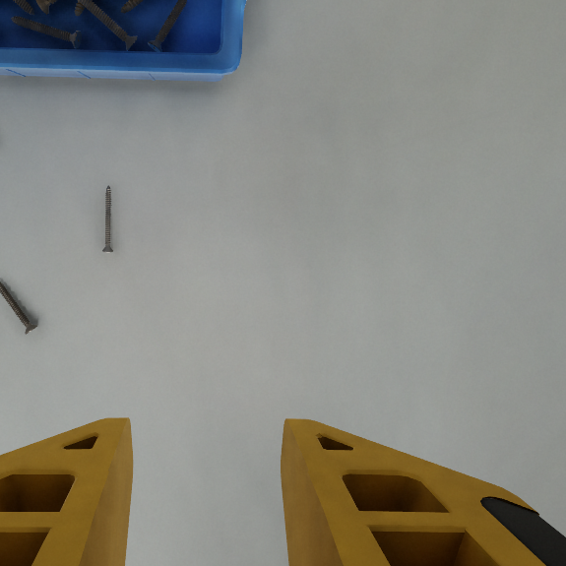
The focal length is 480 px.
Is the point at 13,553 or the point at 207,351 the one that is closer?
the point at 13,553

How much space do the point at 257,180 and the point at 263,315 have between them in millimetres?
64

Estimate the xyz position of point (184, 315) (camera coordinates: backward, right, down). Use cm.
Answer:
(-22.6, -4.8, 1.5)

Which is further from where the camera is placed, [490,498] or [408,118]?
[408,118]

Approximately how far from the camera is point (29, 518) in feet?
0.169

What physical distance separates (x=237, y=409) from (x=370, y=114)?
152mm

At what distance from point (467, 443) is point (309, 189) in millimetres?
152

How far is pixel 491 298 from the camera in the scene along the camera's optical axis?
0.808 feet

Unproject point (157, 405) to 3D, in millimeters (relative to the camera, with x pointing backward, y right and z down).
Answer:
(-236, -64, 61)

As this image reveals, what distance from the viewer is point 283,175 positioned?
216mm

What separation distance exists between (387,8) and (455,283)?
12.5cm

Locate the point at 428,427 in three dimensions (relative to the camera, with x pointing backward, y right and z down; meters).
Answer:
(-0.260, 0.069, 0.072)

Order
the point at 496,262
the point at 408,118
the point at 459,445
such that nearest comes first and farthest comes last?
the point at 408,118 < the point at 496,262 < the point at 459,445

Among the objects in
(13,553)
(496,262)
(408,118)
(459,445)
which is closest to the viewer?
(13,553)

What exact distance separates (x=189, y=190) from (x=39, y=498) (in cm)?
16.5

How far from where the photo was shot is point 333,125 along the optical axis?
8.44 inches

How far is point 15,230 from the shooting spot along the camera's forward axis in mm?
203

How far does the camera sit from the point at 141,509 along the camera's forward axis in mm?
250

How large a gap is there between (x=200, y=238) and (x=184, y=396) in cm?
8.0

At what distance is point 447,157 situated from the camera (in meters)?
0.226

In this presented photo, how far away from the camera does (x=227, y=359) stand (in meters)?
0.235

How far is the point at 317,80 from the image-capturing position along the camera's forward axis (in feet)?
0.684
